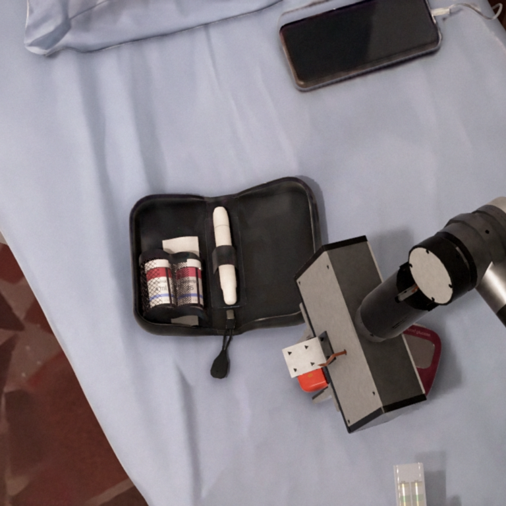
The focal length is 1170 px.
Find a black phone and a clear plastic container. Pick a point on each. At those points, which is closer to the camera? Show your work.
Black phone: pixel (385, 27), depth ≈ 129.6 cm
Clear plastic container: pixel (413, 489), depth ≈ 102.0 cm
Depths: 102.0 < 129.6
Closer: clear plastic container
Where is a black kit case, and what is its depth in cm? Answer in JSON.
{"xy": [278, 240], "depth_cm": 119.4}
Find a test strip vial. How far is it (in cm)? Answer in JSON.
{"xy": [194, 269], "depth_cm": 115.8}
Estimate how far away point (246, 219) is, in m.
1.208
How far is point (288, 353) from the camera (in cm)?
104.3
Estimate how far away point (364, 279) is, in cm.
100.5
